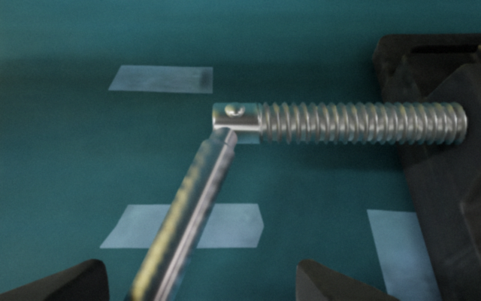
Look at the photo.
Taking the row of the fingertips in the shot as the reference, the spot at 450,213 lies above it.
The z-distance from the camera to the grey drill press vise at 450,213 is 12.8 centimetres.
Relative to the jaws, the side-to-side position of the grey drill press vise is 7.7 centimetres to the right.
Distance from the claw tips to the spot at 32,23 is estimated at 19.0 centimetres.
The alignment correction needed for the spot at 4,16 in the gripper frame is 12.3 centimetres to the left and 5.4 centimetres up.
